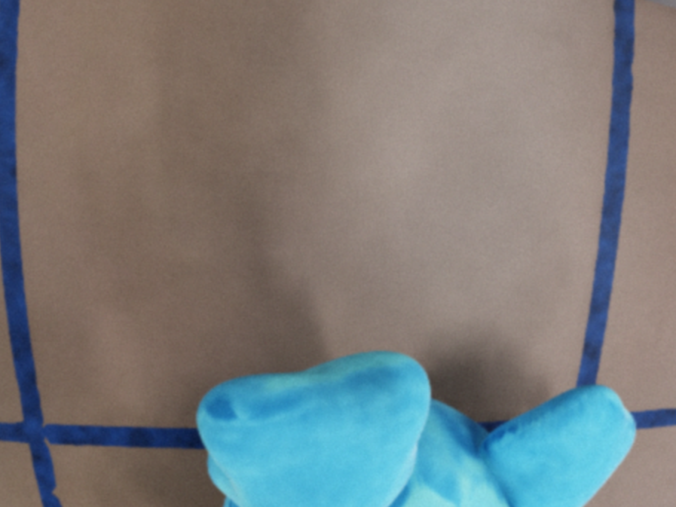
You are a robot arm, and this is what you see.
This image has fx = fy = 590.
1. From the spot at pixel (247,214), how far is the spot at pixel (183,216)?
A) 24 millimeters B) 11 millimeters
A) 24 millimeters
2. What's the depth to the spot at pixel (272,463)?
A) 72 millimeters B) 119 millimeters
B) 119 millimeters
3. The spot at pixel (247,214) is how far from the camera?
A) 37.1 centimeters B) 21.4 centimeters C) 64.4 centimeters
B) 21.4 centimeters
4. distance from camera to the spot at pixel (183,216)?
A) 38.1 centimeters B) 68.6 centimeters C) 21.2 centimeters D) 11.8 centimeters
C) 21.2 centimeters
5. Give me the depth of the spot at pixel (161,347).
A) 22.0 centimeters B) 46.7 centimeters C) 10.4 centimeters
A) 22.0 centimeters
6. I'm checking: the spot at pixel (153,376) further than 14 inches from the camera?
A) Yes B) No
B) No
